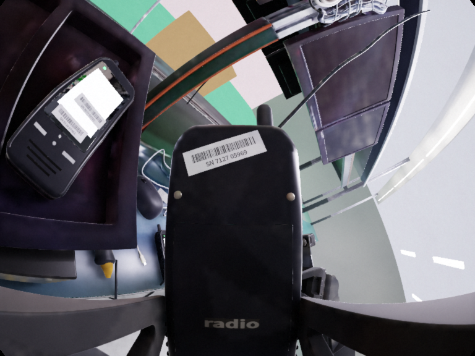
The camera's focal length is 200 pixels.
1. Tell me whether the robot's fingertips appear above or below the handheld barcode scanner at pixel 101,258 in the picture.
below
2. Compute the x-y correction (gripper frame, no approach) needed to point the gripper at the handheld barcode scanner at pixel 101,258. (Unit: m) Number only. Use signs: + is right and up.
[-0.23, -0.07]
